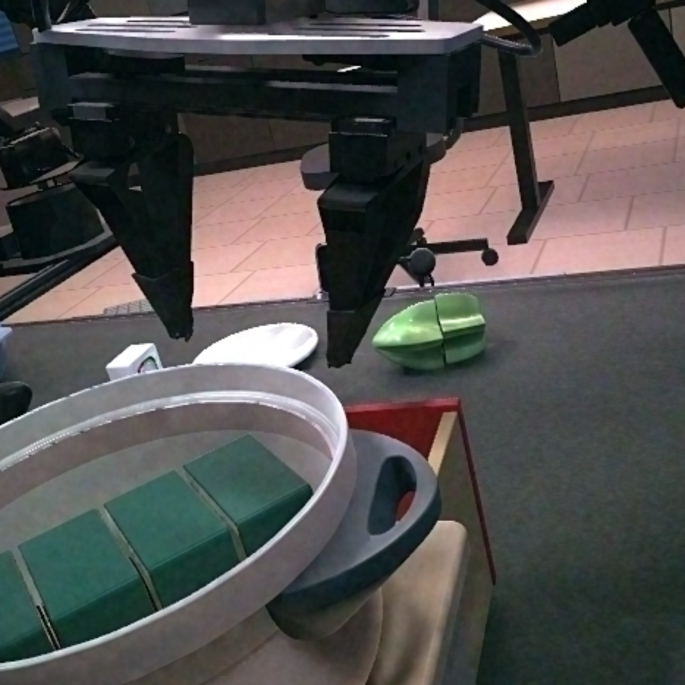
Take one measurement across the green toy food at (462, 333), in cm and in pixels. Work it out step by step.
Actual size ≈ 4.4 cm
Opposite edges: (456, 293), (467, 359)
Apparent size = √((467 − 456)² + (359 − 293)²) = 67 px
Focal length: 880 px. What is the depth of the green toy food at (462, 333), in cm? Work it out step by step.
Distance from the camera = focal length × actual size ÷ apparent size = 880 × 4.4 ÷ 67 = 57.8 cm
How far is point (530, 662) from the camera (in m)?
0.340
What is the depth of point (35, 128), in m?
1.104
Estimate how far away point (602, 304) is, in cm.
62.2
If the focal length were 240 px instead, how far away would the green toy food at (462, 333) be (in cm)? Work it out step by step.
Distance from the camera = focal length × actual size ÷ apparent size = 240 × 4.4 ÷ 67 = 15.8 cm
